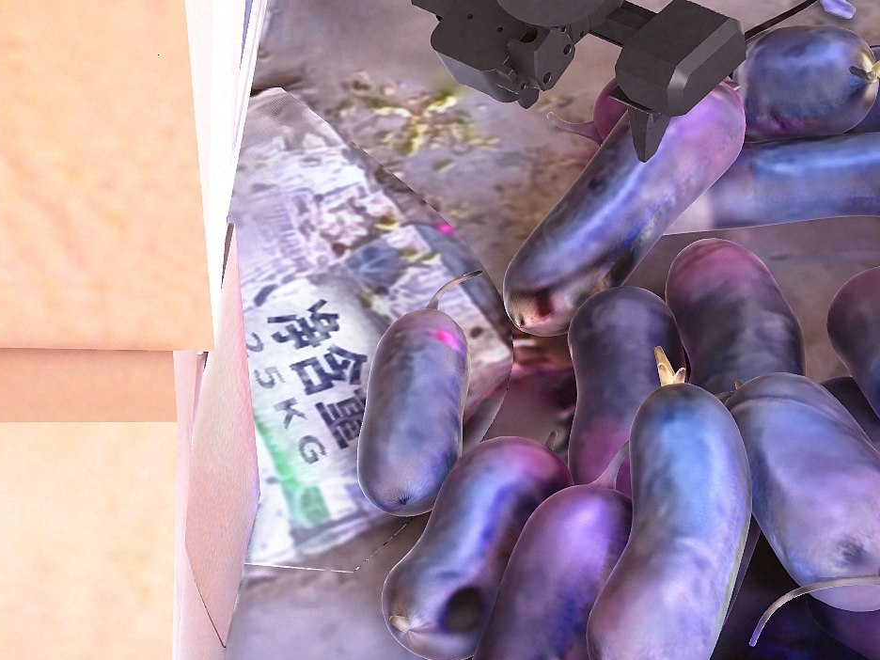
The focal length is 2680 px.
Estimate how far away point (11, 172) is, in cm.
88.9
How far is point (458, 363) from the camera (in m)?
1.427
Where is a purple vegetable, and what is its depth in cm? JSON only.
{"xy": [702, 447], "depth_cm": 127.0}
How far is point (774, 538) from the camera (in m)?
1.267
